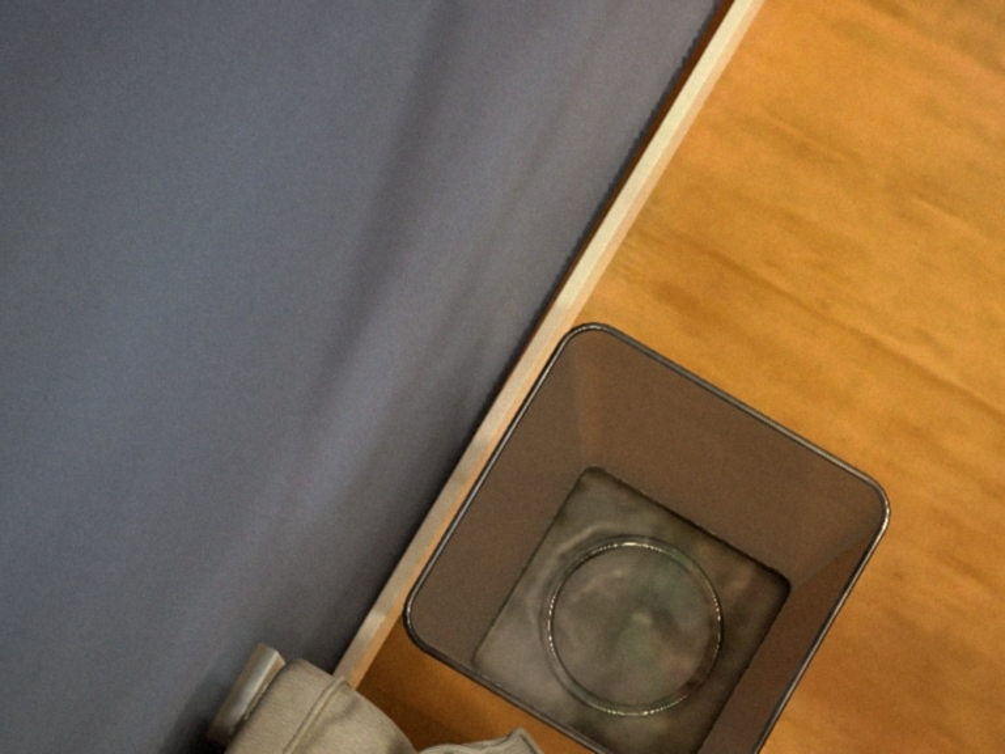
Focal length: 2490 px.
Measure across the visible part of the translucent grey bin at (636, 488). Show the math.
True size ≈ 27.2 cm
Opposite edges: (481, 468), (812, 661)
Size in pixels = √((812 − 481)² + (661 − 468)²) = 383 px
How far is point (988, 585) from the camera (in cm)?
208.7
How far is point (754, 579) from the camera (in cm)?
208.5
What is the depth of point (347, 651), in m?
1.996
